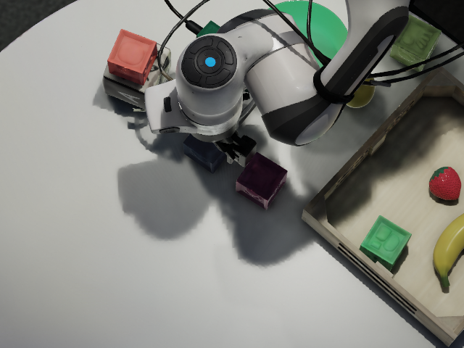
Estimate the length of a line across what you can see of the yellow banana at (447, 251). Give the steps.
Actual size ~ 9.3 cm
Endpoints: (439, 274), (461, 214)
Apparent size = sqrt((461 - 439)**2 + (274 - 214)**2) = 64 px
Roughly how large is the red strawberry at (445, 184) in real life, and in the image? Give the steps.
Actual size ~ 4.7 cm
Endpoints: (445, 166), (445, 199)
Apparent size = 199 - 166 = 33 px
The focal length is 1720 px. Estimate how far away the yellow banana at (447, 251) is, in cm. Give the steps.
Depth = focal length * actual size / apparent size = 1720 * 9.3 / 64 = 249.9 cm
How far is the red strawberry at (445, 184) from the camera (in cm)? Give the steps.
Depth = focal length * actual size / apparent size = 1720 * 4.7 / 33 = 245.0 cm
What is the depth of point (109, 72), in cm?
247.6
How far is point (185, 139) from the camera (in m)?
2.475
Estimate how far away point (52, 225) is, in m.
2.491
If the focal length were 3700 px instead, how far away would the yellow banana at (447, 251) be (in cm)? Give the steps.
Depth = focal length * actual size / apparent size = 3700 * 9.3 / 64 = 537.7 cm
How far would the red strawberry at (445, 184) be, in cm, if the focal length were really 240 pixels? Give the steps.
Depth = focal length * actual size / apparent size = 240 * 4.7 / 33 = 34.2 cm
